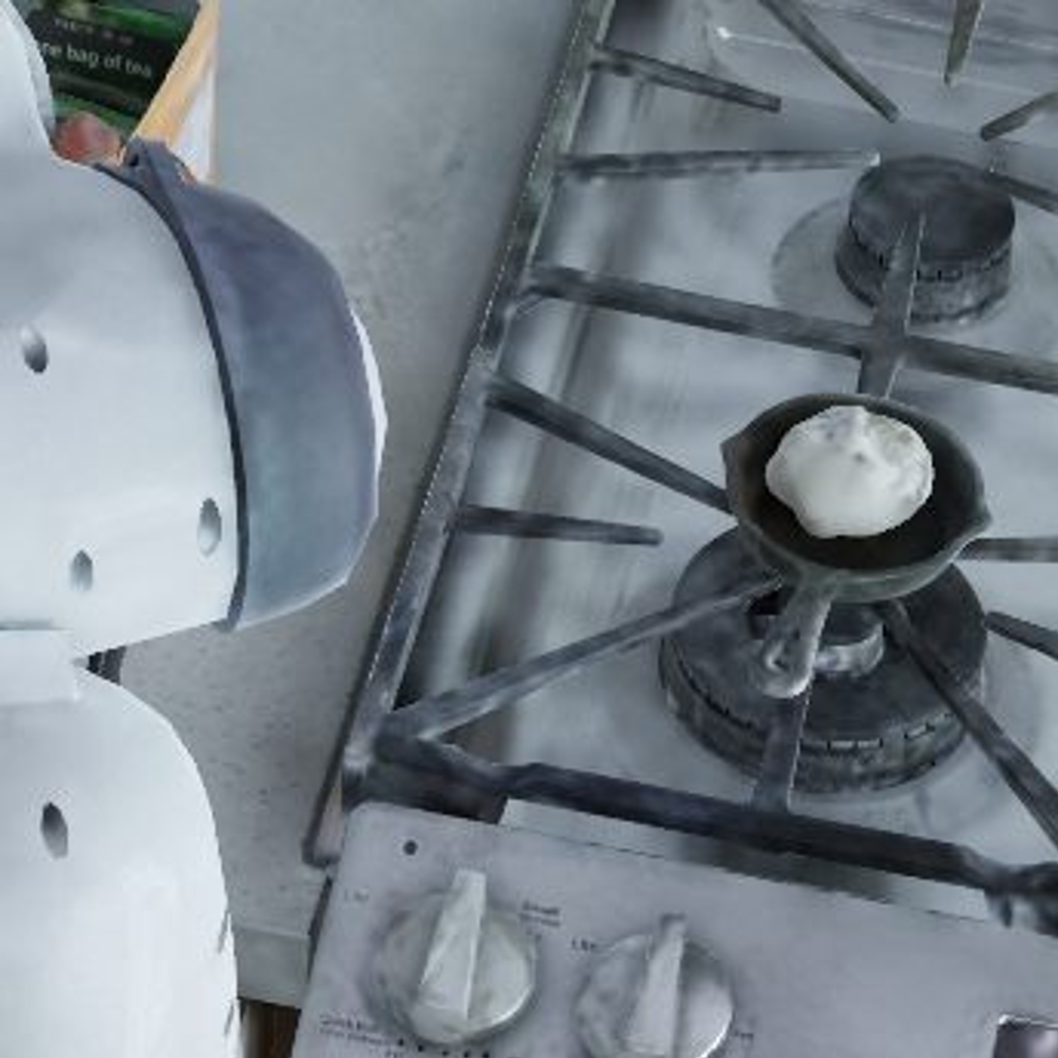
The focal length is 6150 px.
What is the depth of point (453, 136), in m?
2.402
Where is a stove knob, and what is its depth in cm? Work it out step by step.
Location: (684, 991)
Edge pixels: (587, 1049), (721, 965)
Span in the image = √((721 - 587)² + (1049 - 965)²) = 158 px
True span ≈ 5.3 cm
Distance from the camera = focal length × true span / span in the image = 6150 × 5.3 / 158 = 206.3 cm
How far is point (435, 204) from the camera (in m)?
2.373
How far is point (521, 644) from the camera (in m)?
2.242
